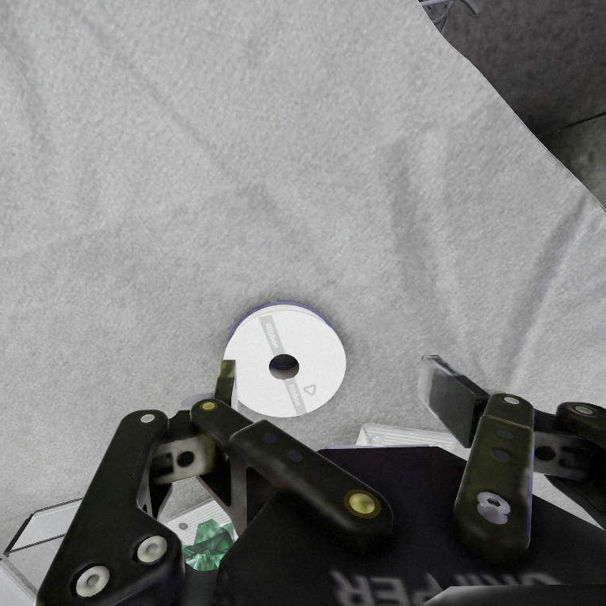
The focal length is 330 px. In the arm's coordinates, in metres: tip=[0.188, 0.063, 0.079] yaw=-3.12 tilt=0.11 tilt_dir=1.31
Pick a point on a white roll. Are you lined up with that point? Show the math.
White roll: pixel (256, 388)
Where the gripper would land: (311, 324)
Error right in the picture: about -0.037 m
Error up in the picture: about -0.049 m
Picture right, in the arm's axes = (cos(yaw), sin(yaw)) = (cos(-3.12), sin(-3.12)) = (-1.000, -0.022)
Picture up, in the arm's axes = (-sin(yaw), cos(yaw)) = (0.022, -1.000)
Move = error right * picture right + error up * picture up = -0.037 * (-1.000, -0.022) + (-0.049) * (0.022, -1.000) = (0.036, 0.050) m
Goal = tip + move = (0.188, 0.063) + (0.036, 0.050) = (0.224, 0.113) m
Length of the move = sqrt(0.036^2 + 0.050^2) = 0.062 m
Lined up (within 0.02 m)? 0.062 >= 0.02, so no
